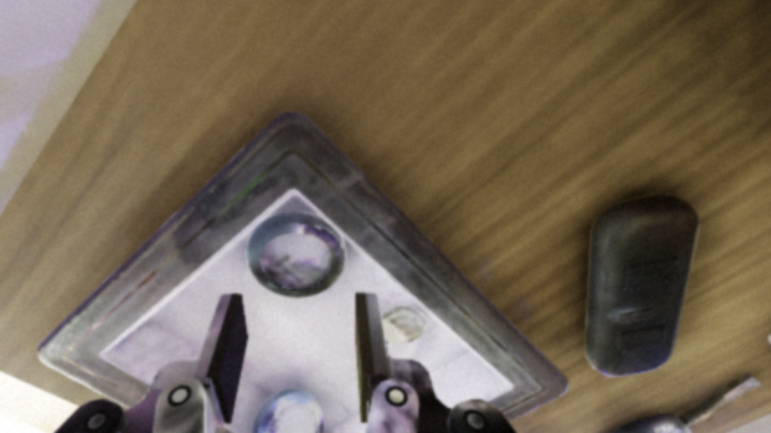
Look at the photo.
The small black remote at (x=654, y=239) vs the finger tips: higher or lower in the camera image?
In the camera image, the small black remote at (x=654, y=239) appears higher than the finger tips.
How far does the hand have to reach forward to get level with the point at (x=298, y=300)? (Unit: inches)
Looks like 0.6 inches.
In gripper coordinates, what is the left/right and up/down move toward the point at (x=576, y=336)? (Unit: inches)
You'd move 5.0 inches right and 1.5 inches down.
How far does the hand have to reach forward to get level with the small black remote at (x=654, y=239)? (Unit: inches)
Looks like 0.3 inches.
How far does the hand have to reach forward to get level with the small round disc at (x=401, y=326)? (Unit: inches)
Looks like 0.6 inches.
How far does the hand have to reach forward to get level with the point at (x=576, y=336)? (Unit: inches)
Looks like 0.9 inches.
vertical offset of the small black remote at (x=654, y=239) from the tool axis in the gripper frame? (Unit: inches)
It's 1.0 inches up.
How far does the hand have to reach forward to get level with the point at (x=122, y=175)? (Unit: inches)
Looks like 0.7 inches.
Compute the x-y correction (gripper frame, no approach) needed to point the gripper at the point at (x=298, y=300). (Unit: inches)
Move 0.1 inches left and 0.4 inches down.
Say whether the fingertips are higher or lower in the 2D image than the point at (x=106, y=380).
In the 2D image, the fingertips appear higher than the point at (x=106, y=380).
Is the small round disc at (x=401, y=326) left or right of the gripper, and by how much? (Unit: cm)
It's 4.2 centimeters right.
